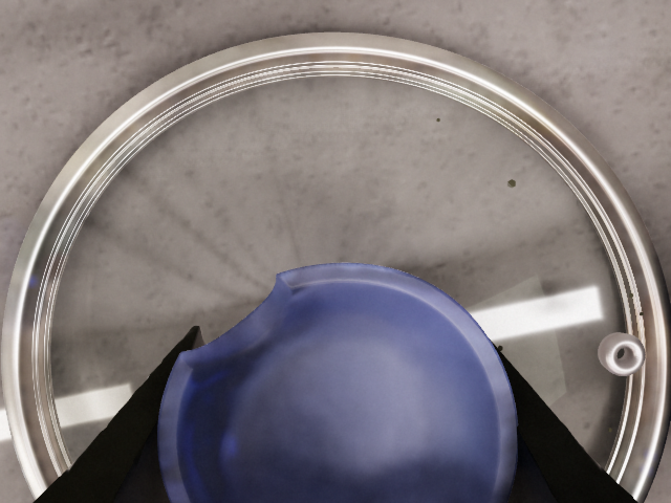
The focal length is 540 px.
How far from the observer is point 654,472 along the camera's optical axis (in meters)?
0.139

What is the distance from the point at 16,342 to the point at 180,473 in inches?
2.78

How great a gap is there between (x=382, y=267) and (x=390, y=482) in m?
0.042

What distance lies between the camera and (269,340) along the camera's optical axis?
0.322ft

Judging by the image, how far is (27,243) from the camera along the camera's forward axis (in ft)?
0.441

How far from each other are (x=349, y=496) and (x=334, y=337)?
30 mm

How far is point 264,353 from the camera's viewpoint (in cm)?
9.9

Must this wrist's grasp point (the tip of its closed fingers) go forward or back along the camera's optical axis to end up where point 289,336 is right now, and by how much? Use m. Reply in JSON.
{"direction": "back", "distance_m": 0.022}

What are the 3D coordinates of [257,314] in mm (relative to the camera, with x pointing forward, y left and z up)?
(97, 14, -11)

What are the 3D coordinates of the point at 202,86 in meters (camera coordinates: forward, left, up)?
(0.135, 0.033, 0.041)

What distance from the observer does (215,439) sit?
9.8cm

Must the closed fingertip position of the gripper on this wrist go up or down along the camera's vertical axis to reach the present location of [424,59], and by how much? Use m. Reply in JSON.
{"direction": "up", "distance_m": 0.068}

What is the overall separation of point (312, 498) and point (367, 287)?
1.67 inches

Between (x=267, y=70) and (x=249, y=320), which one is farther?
(x=267, y=70)

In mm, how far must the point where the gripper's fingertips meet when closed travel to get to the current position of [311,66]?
69

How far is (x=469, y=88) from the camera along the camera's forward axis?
0.448 feet

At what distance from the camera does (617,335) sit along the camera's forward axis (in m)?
0.122

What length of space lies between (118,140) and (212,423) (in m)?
0.077

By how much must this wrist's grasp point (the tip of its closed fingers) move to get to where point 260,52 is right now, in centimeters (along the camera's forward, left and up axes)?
(1.1, 1.9, 6.9)

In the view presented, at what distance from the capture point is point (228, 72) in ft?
0.439

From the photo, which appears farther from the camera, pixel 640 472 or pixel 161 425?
pixel 640 472

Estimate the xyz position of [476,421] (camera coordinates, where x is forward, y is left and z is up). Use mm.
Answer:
(96, -25, -30)

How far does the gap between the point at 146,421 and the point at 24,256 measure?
67 mm

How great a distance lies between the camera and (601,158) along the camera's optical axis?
135 millimetres
